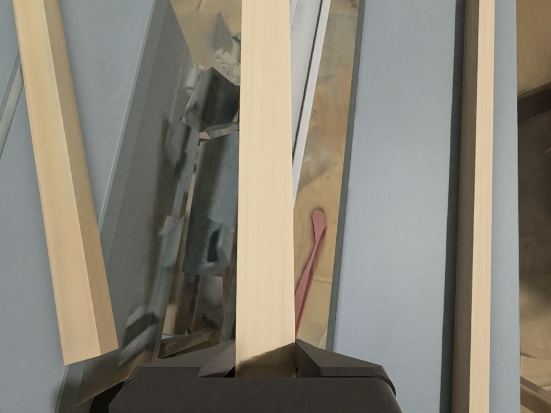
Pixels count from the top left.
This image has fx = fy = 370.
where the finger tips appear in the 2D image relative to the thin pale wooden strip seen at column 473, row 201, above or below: below
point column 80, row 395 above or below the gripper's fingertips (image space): below
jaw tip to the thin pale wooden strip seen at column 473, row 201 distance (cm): 18.3
